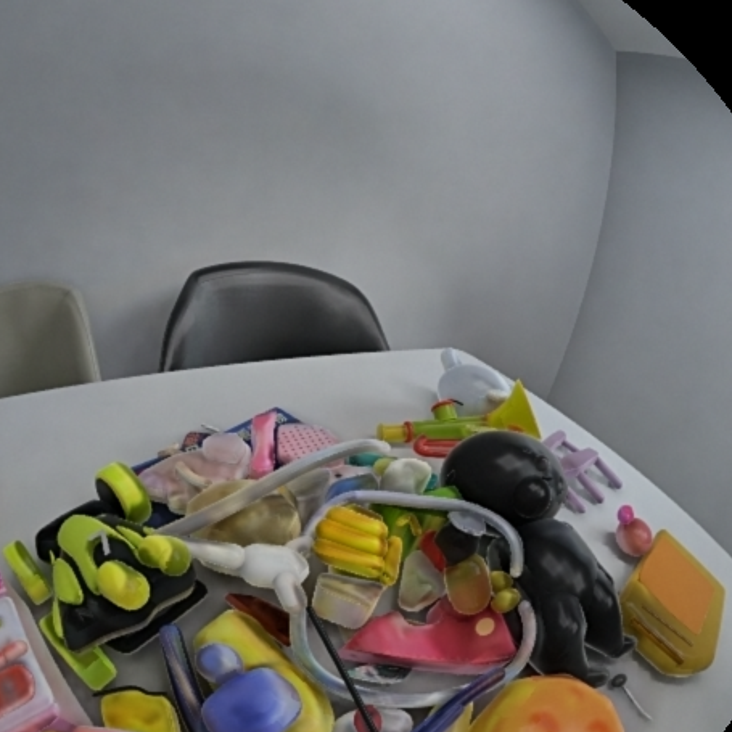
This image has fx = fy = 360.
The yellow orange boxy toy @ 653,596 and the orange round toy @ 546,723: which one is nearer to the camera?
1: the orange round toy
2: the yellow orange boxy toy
1
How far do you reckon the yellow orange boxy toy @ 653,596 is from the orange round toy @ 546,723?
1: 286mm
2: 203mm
2
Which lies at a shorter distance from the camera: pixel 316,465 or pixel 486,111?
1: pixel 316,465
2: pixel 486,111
1
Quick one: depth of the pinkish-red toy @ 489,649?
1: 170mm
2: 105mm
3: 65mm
1
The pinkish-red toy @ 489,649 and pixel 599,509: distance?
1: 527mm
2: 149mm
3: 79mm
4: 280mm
4
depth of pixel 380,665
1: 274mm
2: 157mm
2
